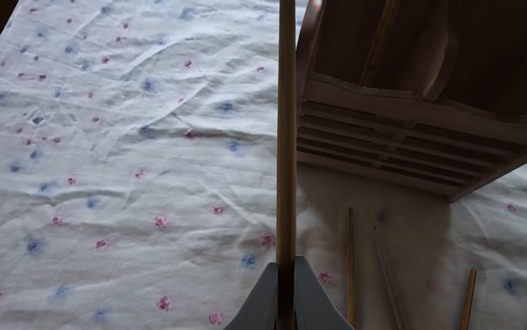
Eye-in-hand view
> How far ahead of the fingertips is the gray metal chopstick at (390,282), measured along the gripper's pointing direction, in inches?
4.1 inches more.
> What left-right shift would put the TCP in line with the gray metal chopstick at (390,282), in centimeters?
I'd say 7.7 centimeters right.
